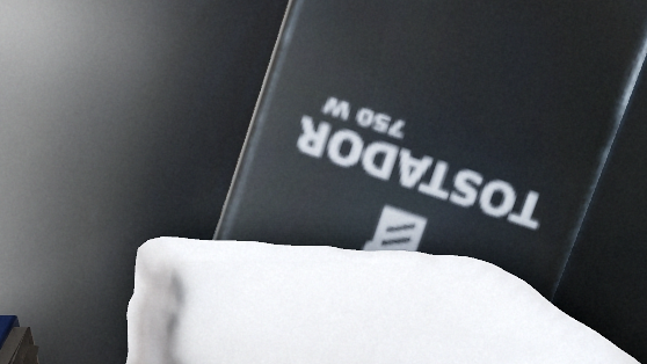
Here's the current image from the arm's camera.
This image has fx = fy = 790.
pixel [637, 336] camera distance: 5.7 inches.
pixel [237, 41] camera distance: 5.5 inches.
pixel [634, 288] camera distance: 5.7 inches.
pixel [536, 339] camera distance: 4.7 inches.
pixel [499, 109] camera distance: 5.5 inches.
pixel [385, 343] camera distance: 4.8 inches.
